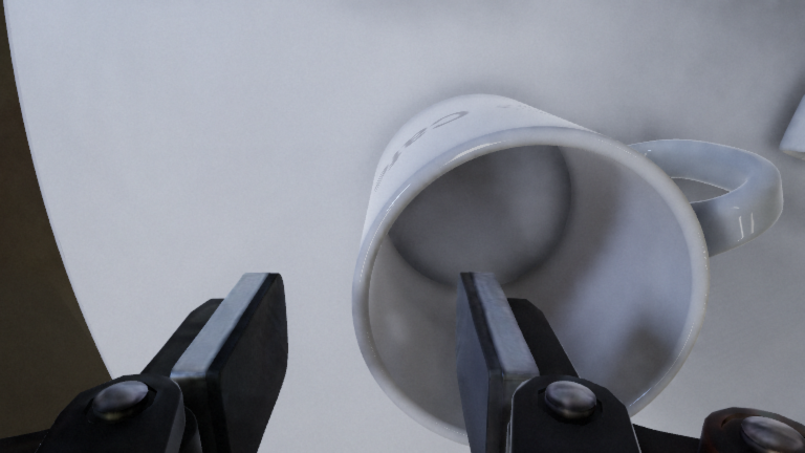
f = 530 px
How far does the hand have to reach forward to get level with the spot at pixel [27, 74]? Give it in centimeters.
11.1 cm

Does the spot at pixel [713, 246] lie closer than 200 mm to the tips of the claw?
yes

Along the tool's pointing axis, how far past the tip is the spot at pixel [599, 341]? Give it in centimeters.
4.2 cm

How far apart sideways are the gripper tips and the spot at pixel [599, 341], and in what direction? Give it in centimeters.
right by 6.3 cm

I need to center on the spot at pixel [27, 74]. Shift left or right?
left

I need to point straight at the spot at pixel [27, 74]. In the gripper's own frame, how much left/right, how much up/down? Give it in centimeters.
left by 13.3 cm / up by 4.2 cm

